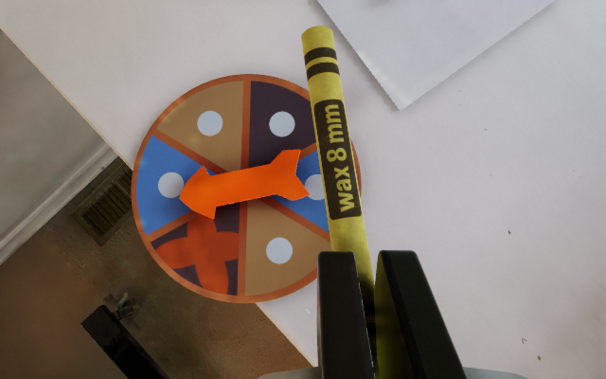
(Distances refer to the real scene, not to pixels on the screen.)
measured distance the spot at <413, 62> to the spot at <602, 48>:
8.3 cm
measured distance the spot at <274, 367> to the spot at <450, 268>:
116.8 cm
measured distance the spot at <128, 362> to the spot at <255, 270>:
114.3 cm
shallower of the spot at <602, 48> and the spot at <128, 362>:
The spot at <602, 48>
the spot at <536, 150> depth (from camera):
18.1 cm
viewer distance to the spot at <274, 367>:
123.0 cm
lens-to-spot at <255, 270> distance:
17.6 cm
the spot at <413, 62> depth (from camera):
18.3 cm
